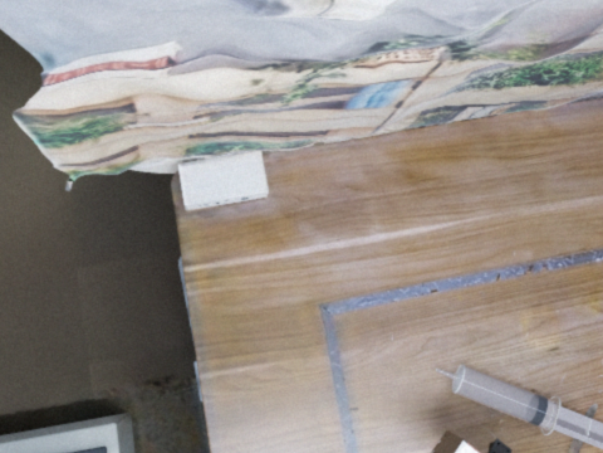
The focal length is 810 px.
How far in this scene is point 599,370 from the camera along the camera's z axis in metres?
1.374

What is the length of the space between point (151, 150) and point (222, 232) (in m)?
0.228

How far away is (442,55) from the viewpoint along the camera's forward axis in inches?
37.10

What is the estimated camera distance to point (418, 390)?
1340mm

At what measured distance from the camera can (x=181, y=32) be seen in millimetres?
777

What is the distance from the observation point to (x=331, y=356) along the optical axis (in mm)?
1334

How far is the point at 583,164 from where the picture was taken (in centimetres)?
142.5

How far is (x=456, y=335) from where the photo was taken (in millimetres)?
1359

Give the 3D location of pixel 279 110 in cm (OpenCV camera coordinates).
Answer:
(-3.0, -15.7, 108.1)

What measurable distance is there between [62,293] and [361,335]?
1.092 m

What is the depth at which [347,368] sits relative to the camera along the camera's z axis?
4.375 feet

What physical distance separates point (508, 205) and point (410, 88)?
43.3 cm

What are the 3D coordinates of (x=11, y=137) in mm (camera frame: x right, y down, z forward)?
(-800, -245, 2199)

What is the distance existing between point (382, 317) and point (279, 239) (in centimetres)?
21.2
